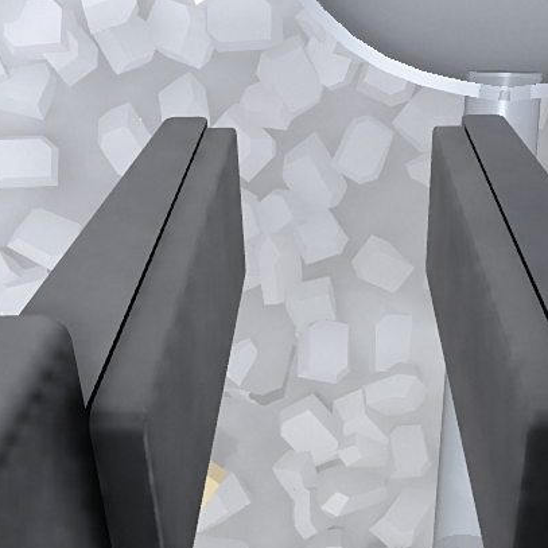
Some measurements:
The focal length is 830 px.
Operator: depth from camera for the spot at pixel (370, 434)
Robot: I'd say 0.171 m.
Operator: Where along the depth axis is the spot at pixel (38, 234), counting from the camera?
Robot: I'd estimate 0.161 m.
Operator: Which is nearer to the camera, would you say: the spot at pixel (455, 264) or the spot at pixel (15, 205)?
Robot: Closer: the spot at pixel (455, 264)
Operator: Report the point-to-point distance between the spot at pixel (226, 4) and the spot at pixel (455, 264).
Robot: Roughly 0.101 m in a straight line.
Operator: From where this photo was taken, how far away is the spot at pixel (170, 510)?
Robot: Maybe 0.051 m.
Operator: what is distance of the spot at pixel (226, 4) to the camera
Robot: I'd say 0.154 m.
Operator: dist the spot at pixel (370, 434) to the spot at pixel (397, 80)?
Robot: 0.072 m
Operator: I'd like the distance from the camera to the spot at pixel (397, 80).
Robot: The depth is 0.155 m.
